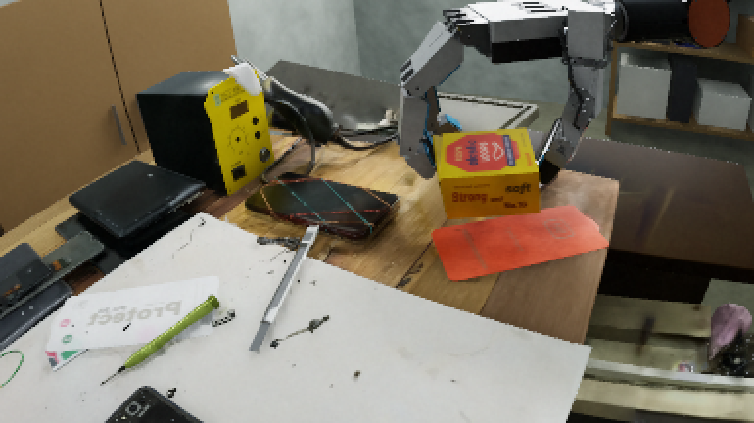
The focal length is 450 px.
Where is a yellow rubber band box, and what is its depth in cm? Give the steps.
Pixel: (480, 157)
Edges: (437, 177), (538, 170)
Size in the image = √((538 - 437)² + (177 - 170)²) = 101 px
Real size ≈ 8.5 cm
Depth = focal length · real size / size in the image = 450 · 8.5 / 101 = 37.9 cm
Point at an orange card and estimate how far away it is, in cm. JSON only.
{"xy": [523, 243], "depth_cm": 39.3}
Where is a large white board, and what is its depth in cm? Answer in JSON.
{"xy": [375, 375], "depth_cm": 26.3}
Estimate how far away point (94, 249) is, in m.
0.397
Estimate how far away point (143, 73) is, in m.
1.307
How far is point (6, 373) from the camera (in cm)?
23.6
